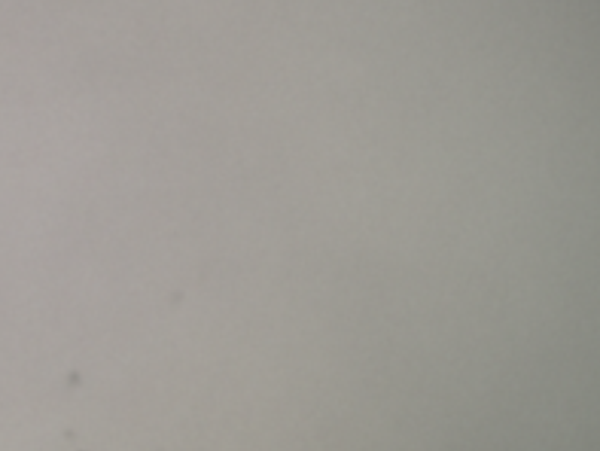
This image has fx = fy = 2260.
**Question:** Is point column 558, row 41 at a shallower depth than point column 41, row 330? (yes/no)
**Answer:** No

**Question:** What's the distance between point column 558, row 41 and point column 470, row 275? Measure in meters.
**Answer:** As the crow flies, point column 558, row 41 to point column 470, row 275 is 0.03 m.

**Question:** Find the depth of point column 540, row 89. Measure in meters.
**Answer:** Judging by eye, point column 540, row 89 is 0.29 m from the camera.

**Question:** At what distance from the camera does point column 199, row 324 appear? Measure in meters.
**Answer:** Point column 199, row 324 has a depth from the camera of 0.26 m.

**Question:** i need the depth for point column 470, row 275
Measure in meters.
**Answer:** From where the picture was taken, point column 470, row 275 is about 0.28 m away.

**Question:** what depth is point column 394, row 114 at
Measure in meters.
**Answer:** Along the camera's viewing axis, point column 394, row 114 is 0.27 m out.

